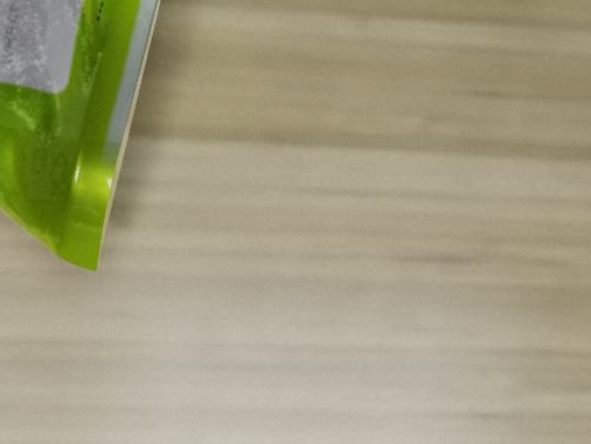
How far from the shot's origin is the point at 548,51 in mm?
256

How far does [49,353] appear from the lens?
259 mm

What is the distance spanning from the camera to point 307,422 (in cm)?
27.3

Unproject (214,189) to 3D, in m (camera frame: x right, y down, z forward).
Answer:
(-0.022, -0.009, 0.254)

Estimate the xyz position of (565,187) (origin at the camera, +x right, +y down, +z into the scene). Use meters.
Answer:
(0.075, -0.010, 0.266)

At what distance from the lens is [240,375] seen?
0.877 feet

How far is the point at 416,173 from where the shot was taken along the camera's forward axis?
0.852 feet

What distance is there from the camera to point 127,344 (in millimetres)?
261

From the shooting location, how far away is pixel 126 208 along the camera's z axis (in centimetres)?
25.3

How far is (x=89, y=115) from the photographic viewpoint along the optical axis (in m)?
0.221

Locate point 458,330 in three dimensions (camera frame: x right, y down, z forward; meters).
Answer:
(0.046, 0.030, 0.272)

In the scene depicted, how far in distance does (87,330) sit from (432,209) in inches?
3.91

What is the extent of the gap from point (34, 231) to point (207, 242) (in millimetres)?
49

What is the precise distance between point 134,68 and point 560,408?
15.7 centimetres

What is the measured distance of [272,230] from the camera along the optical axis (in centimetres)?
25.9
